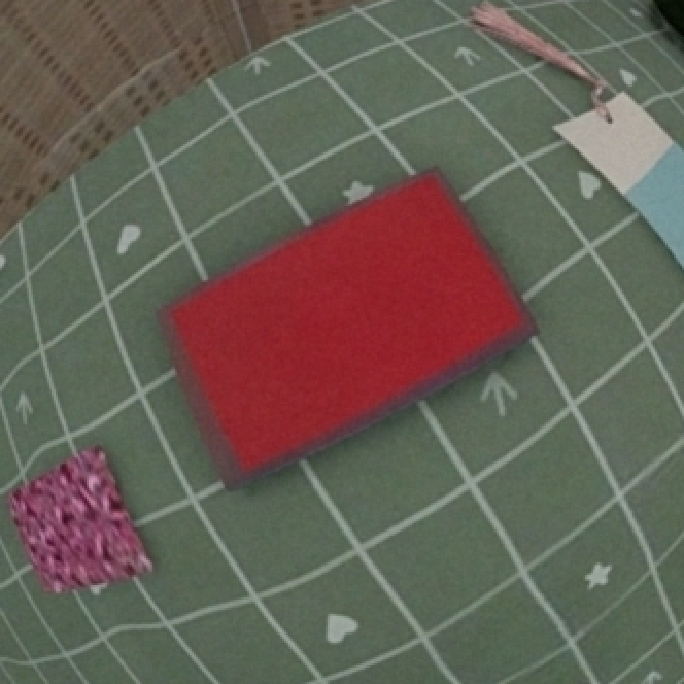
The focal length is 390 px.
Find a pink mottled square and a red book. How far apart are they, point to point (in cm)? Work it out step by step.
Pink mottled square: pixel (93, 544), depth ≈ 12.7 cm
Red book: pixel (308, 349), depth ≈ 12.9 cm
Gap in the image plane ≈ 13.6 cm
Depth gap = 12.9 - 12.7 = 0.2 cm
Distance = √(gap in the image plane² + depth gap²) = √(13.6² + 0.2²) = 13.6 cm
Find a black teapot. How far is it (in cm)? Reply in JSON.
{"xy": [682, 15], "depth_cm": 15.0}
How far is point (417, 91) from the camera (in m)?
0.165
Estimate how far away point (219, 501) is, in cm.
13.3
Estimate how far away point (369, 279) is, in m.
0.133
